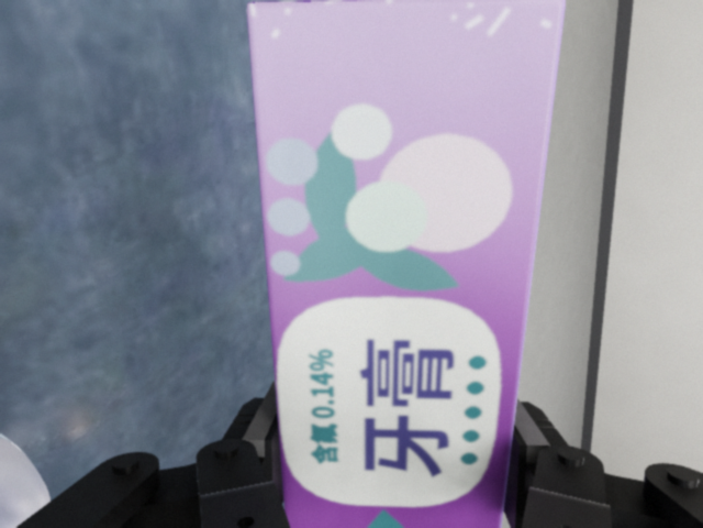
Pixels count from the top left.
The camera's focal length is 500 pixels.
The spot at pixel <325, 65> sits 9 cm from the camera.
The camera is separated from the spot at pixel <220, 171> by 36 cm.
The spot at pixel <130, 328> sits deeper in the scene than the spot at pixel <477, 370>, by 22 cm.
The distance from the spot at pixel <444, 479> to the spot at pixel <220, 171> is 29 cm.
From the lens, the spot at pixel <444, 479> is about 12 cm away.
